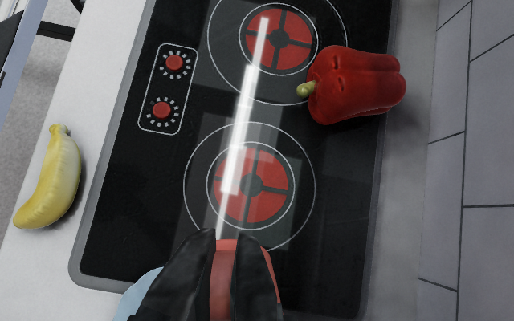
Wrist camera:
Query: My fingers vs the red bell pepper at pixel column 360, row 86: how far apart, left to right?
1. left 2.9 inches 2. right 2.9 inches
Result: 2.
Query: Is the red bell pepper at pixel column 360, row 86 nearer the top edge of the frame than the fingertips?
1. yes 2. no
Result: 1.
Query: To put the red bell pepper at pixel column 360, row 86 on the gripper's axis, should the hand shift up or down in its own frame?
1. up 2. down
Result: 1.
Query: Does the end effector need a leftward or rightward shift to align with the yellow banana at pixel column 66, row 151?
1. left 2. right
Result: 1.
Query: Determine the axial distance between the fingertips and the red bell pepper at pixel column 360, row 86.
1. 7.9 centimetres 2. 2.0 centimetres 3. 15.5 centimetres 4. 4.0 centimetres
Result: 1.
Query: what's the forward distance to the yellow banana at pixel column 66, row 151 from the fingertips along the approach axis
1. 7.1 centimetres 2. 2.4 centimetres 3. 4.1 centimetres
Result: 1.
